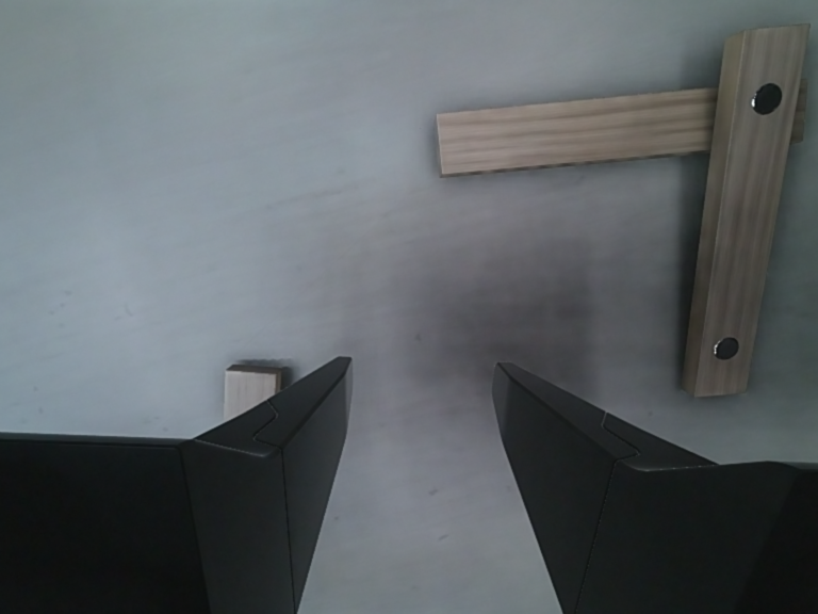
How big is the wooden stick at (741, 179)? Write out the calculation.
Physical size ≈ 10.9 cm
Edges: (704, 396), (768, 26)
Size in the image = √((768 − 704)² + (396 − 26)²) = 375 px
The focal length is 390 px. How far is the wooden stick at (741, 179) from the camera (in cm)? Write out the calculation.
Depth = focal length × physical size / size in the image = 390 × 10.9 / 375 = 11.3 cm
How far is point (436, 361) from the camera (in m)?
0.138
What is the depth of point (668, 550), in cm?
4.8
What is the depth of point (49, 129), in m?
0.126
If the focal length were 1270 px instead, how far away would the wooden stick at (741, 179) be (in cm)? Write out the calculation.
Depth = focal length × physical size / size in the image = 1270 × 10.9 / 375 = 36.9 cm
